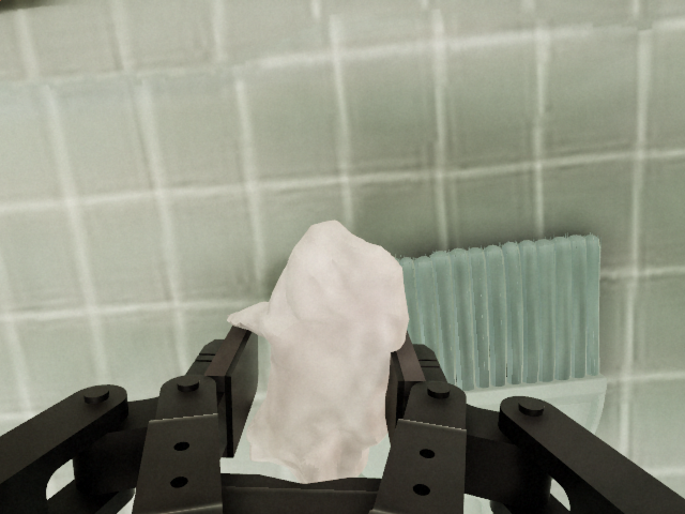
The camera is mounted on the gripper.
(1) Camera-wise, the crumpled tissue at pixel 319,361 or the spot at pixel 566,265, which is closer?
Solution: crumpled tissue at pixel 319,361
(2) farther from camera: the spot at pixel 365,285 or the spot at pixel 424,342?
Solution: spot at pixel 424,342
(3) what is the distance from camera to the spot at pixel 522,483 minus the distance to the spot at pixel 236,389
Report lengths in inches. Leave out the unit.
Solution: -0.8
